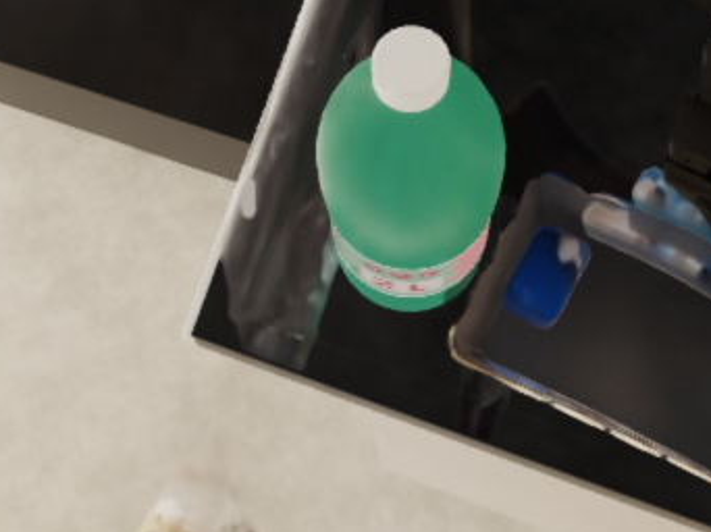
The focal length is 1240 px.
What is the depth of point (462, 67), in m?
0.530
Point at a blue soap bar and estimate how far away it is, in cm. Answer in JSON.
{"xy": [527, 287], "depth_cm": 69.0}
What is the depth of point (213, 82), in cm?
147.7
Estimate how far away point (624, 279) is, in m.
0.725
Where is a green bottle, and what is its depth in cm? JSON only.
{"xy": [416, 240], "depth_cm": 56.1}
